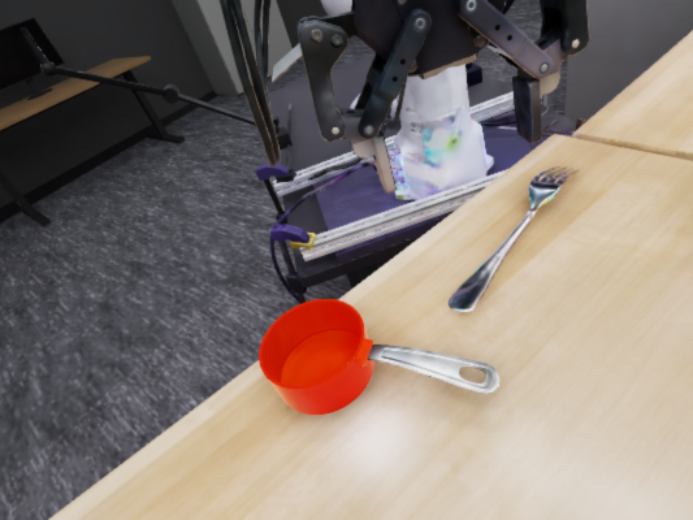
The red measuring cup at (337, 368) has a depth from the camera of 11.6 inches.
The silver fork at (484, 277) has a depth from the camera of 12.6 inches.
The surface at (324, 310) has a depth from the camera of 12.1 inches.
